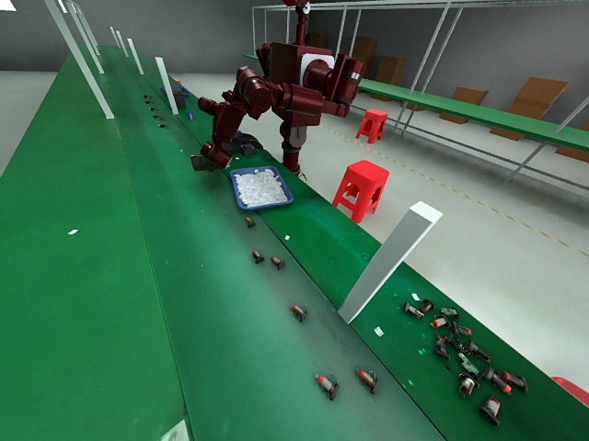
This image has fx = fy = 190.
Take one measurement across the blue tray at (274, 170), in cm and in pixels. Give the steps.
True size ≈ 25.2 cm
Edges: (234, 191), (285, 183)
Size in the image = √((285 − 234)² + (191 − 183)²) = 52 px
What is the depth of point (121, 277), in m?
0.559
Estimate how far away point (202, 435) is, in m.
0.362
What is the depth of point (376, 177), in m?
1.725
